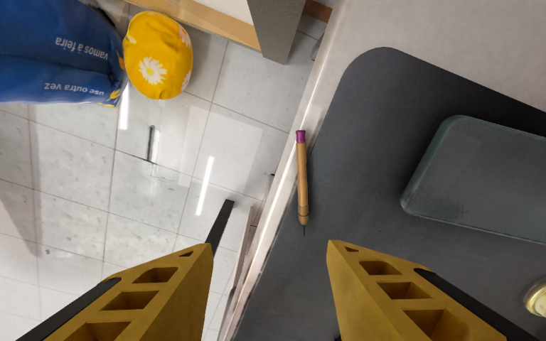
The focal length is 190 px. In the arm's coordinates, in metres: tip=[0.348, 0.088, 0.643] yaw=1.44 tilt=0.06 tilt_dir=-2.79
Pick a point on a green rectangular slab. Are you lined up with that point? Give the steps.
Green rectangular slab: at (503, 162)
Where the gripper would land: (274, 116)
Offset right in the picture: about 0.165 m
Offset up in the picture: about 0.023 m, after correcting for the viewing angle (in raw pixels, the point is below the landing spot)
Picture right, in the arm's axes = (cos(yaw), sin(yaw)) = (cos(1.44), sin(1.44)) = (0.130, 0.991)
Picture up, in the arm's axes = (-sin(yaw), cos(yaw)) = (-0.991, 0.130)
Move = offset right * picture right + offset up * picture up = 0.165 * (0.130, 0.991) + 0.023 * (-0.991, 0.130) = (-0.001, 0.167) m
New position = tip + move = (0.348, 0.088) + (-0.001, 0.167) = (0.347, 0.255) m
Length of the move = sqrt((-0.001)^2 + 0.167^2) = 0.167 m
Lined up (within 0.02 m)? 0.167 >= 0.02, so no
